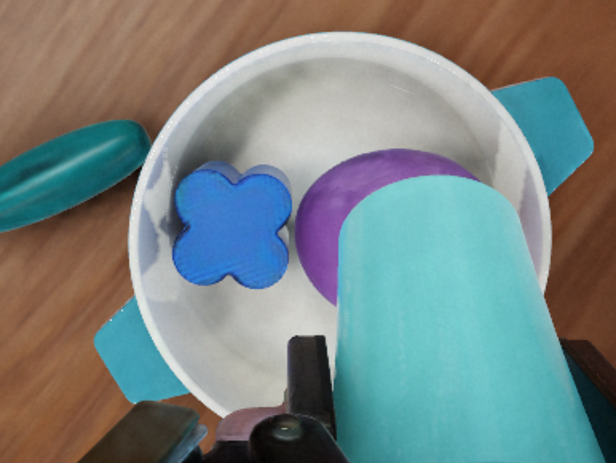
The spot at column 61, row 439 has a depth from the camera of 12.3in.
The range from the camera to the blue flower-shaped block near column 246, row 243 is 10.2in.
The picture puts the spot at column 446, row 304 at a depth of 5.6in.
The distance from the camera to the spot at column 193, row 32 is 11.4in.
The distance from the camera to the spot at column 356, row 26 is 11.4in.
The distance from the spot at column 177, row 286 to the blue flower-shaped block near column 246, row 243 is 1.6in.
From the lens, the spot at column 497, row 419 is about 4.9in away.
